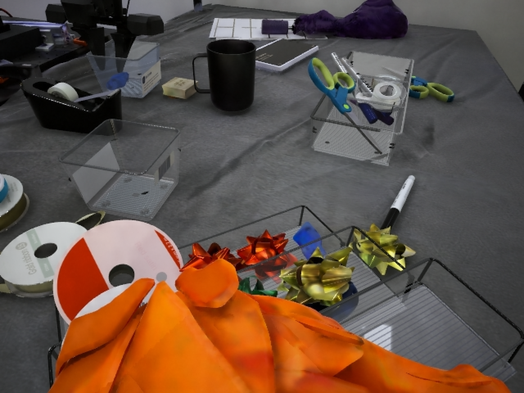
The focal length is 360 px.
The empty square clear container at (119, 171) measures 13.2 cm across.
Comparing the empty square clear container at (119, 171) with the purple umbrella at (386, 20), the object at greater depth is the purple umbrella.
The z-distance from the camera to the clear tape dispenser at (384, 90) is 61.0 cm.
